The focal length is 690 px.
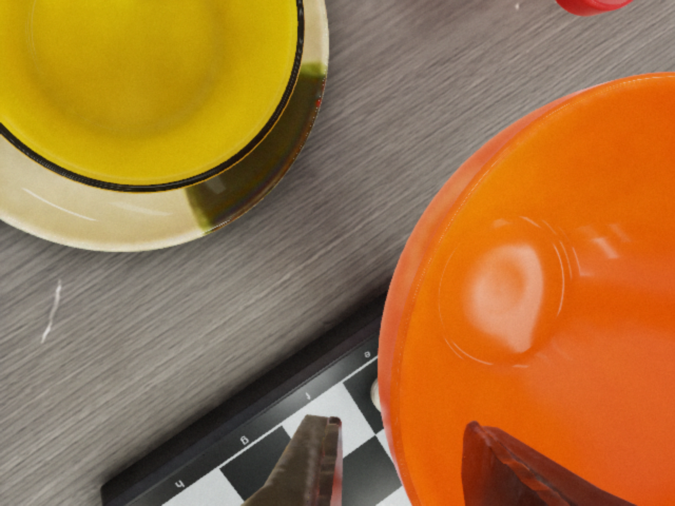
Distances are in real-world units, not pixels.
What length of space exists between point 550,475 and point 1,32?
21.1 centimetres

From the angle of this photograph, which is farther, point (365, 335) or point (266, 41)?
point (365, 335)

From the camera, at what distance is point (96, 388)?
0.285 m

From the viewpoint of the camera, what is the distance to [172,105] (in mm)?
258

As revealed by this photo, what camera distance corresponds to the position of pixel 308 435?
0.361ft

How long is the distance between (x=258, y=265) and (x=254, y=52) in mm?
98

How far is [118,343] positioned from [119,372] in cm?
1.3

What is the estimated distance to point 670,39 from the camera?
1.108 ft

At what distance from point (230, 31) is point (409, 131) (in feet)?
0.304

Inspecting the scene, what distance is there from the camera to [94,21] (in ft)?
0.799

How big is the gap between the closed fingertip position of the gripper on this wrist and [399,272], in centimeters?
2.6

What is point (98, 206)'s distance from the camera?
0.260 metres

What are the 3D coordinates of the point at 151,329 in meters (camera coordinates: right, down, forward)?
(-0.078, 0.032, 0.287)

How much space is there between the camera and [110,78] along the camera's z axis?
0.817 feet

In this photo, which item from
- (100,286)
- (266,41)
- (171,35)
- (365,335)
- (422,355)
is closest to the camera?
(422,355)

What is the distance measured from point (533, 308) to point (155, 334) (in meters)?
0.162

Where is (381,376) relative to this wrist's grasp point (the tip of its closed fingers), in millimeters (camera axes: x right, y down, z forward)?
(-4, -5, 8)

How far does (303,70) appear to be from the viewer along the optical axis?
26.9cm

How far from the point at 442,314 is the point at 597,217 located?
0.049 m

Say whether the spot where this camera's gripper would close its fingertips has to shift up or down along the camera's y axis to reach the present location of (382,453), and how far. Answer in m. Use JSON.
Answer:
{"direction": "down", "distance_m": 0.063}

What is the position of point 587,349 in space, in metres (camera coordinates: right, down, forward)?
(0.071, 0.027, 0.196)

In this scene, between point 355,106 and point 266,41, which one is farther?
point 355,106

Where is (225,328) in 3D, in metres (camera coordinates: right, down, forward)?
(-0.048, 0.033, 0.297)

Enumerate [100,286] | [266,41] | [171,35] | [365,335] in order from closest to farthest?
[266,41] < [171,35] < [100,286] < [365,335]

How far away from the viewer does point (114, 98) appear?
25.1 cm

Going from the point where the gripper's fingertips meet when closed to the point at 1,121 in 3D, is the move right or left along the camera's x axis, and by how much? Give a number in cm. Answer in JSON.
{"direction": "left", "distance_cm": 9.5}

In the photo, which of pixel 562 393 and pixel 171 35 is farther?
pixel 171 35
